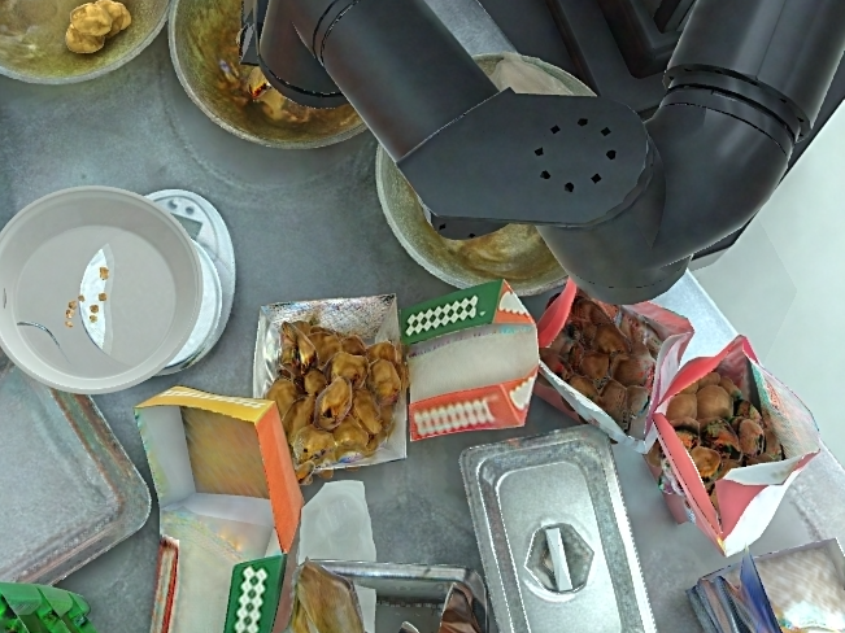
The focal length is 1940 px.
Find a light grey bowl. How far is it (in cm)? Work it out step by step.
Position in the image: (147, 276)
Edges: (93, 185), (93, 394)
Span in the image = 394 - 185 = 209 px
Real span ≈ 15.8 cm
Depth = focal length · real span / span in the image = 1940 · 15.8 / 209 = 146.7 cm
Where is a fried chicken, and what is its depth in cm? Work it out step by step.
Position in the image: (336, 415)
Edges: (265, 395), (391, 422)
Span in the image = √((391 - 265)² + (422 - 395)²) = 129 px
Real span ≈ 9.8 cm
Depth = focal length · real span / span in the image = 1940 · 9.8 / 129 = 147.4 cm
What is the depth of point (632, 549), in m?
1.365
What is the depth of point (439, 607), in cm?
145.4
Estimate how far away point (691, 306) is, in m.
1.528
